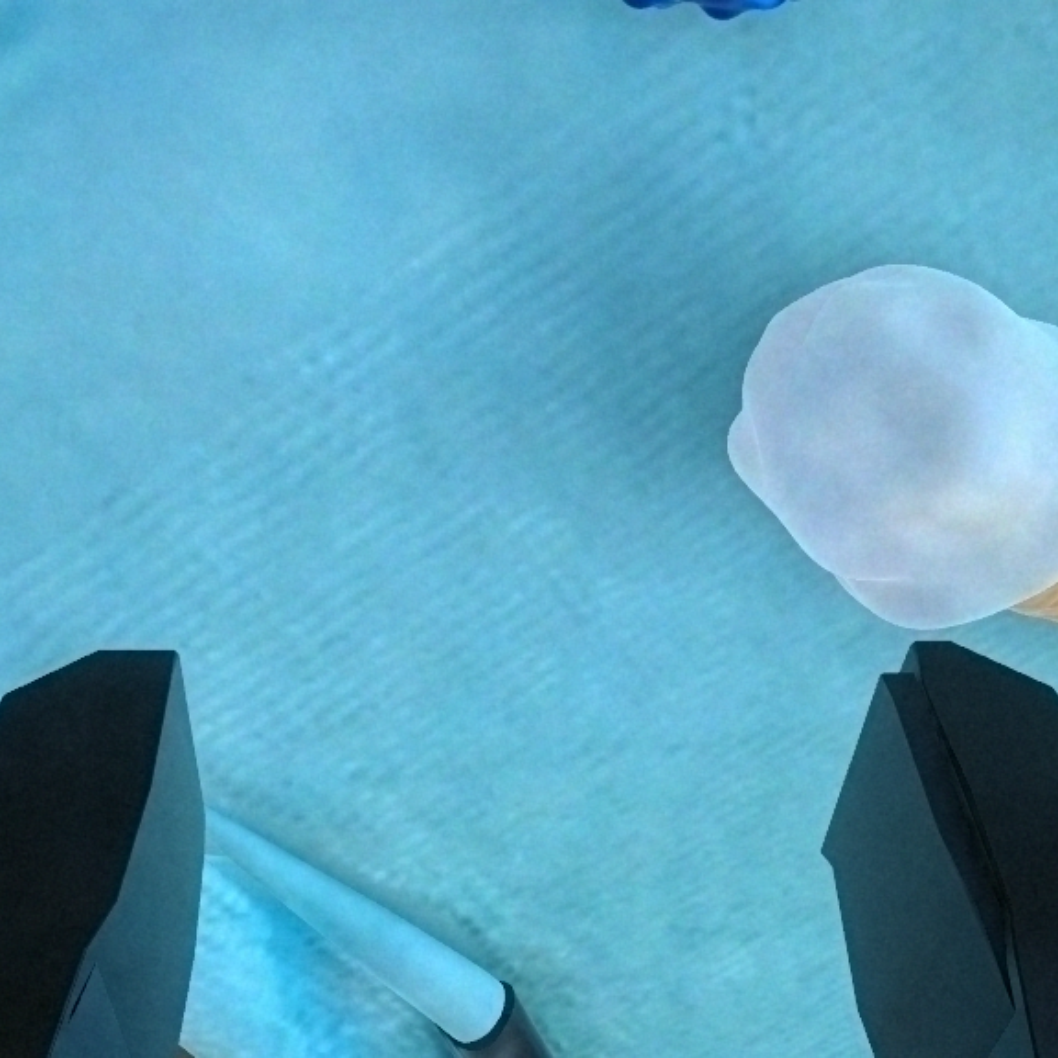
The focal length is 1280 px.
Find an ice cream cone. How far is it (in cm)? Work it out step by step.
Location: (1009, 465)
Edge pixels: (941, 627), (958, 277)
Apparent size = sqrt((958 - 941)^2 + (627 - 277)^2) = 350 px
True size: about 4.2 cm
Depth = focal length * true size / apparent size = 1280 * 4.2 / 350 = 15.4 cm
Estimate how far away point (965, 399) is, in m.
0.140
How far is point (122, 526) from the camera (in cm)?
18.2
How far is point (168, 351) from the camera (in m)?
0.173
